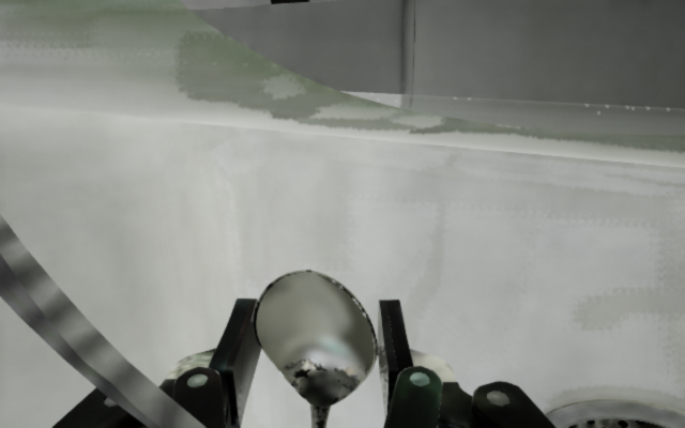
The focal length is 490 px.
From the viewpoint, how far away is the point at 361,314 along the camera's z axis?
148 millimetres

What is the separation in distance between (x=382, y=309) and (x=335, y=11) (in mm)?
504

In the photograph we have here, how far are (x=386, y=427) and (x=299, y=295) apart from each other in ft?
0.176

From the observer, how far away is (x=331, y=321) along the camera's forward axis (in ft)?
0.541

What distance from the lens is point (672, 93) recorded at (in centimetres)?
69.4

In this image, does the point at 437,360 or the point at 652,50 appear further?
the point at 652,50

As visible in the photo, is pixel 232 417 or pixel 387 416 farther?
pixel 232 417

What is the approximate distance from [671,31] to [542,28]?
165mm

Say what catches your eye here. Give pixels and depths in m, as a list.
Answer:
- metal spoon (295, 324): 0.168 m

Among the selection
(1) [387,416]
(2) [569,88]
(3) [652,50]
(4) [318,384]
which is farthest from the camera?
(2) [569,88]

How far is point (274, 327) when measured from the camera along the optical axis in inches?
6.51

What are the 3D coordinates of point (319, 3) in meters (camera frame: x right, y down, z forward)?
(-0.026, -0.234, 0.547)

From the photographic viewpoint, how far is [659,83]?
2.282ft

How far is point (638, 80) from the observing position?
0.705 meters

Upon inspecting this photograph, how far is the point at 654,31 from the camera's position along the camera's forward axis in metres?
0.675

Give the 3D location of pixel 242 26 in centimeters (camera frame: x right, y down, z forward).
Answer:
(-8.8, -16.4, 43.0)

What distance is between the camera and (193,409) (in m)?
0.117

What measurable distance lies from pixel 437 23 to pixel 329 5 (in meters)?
0.285
